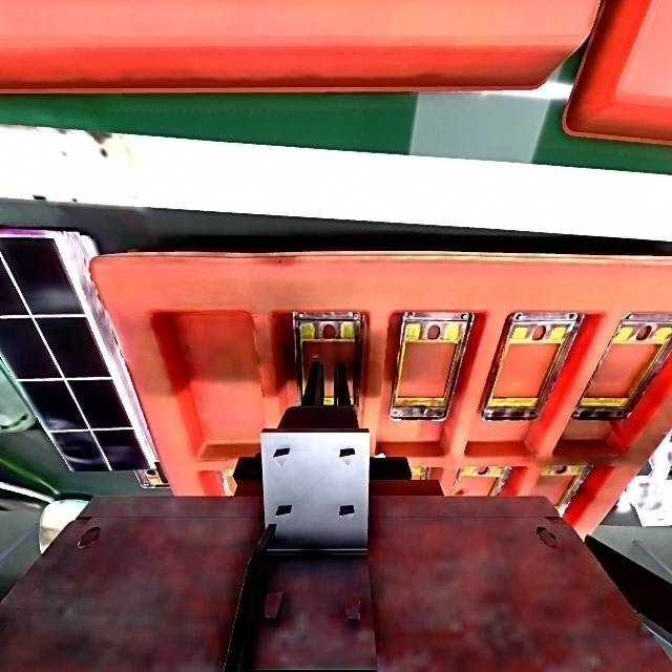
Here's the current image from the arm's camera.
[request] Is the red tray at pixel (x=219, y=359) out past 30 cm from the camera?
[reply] No
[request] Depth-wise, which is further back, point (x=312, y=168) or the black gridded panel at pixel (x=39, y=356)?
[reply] The black gridded panel at pixel (x=39, y=356)
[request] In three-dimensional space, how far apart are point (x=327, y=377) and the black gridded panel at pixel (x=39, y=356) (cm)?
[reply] 25 cm
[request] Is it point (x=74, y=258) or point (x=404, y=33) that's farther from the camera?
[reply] Point (x=74, y=258)
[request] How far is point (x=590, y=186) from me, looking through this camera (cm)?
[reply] 16 cm
